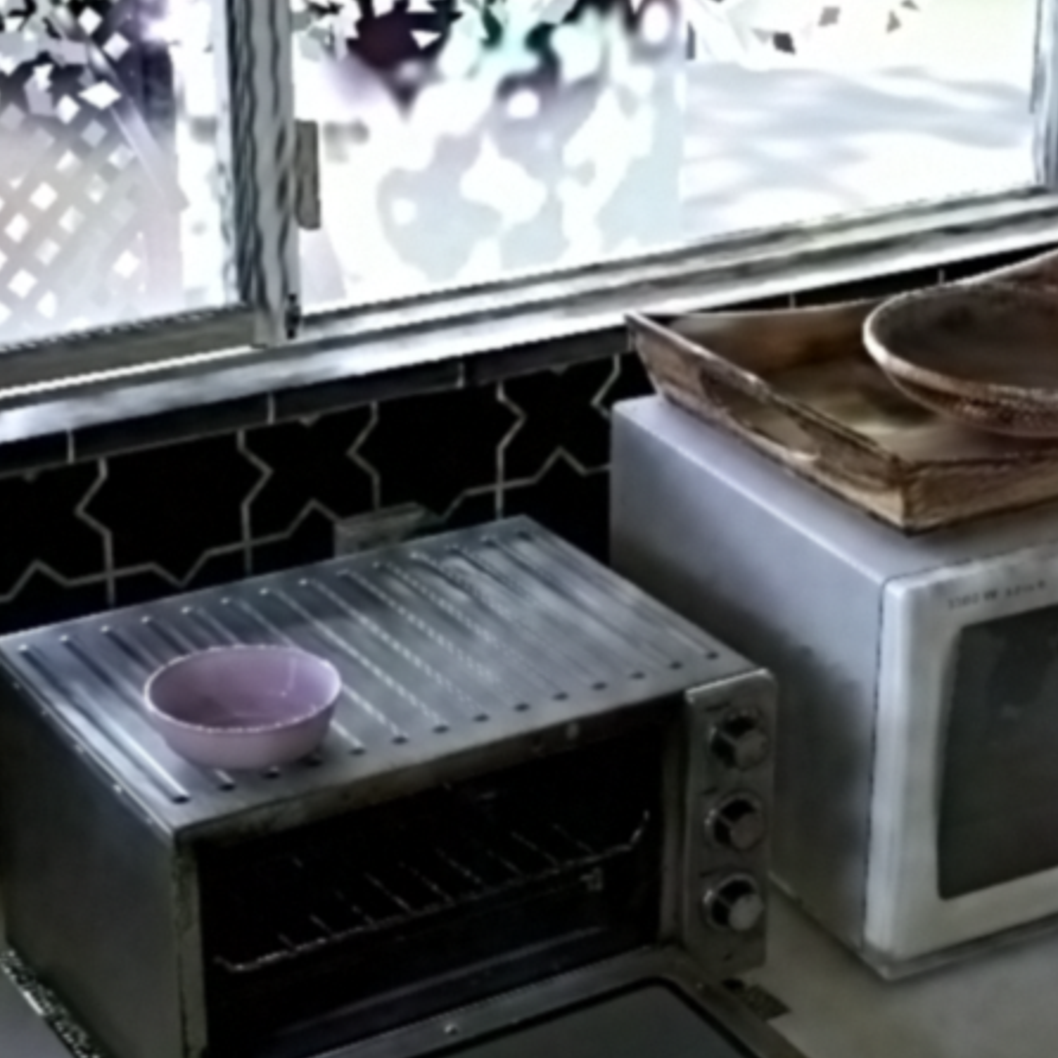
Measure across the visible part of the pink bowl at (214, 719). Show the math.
Actual size: about 10.6 cm
Opposite edges: (151, 709), (334, 709)
Size in the image = 334 - 151 = 183 px
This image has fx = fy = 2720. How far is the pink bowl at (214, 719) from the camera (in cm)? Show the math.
Distance from the camera = focal length * actual size / size in the image = 2720 * 10.6 / 183 = 157.6 cm
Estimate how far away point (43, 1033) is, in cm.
180.7
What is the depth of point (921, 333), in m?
2.098
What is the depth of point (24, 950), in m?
1.826
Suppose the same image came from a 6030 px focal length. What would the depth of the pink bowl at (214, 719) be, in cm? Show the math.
Distance from the camera = focal length * actual size / size in the image = 6030 * 10.6 / 183 = 349.3 cm
